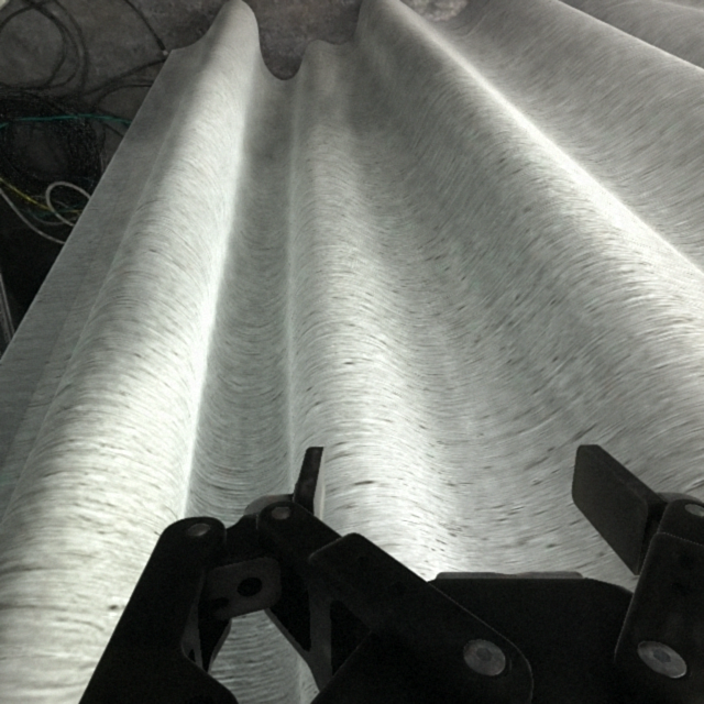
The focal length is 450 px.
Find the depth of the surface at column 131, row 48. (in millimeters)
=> 1190mm
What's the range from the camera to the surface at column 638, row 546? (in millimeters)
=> 119mm
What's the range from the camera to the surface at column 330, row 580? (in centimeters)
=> 8.4cm
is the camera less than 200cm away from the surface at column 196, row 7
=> yes
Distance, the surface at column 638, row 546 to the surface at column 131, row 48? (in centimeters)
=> 151.8cm
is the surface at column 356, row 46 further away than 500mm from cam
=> yes
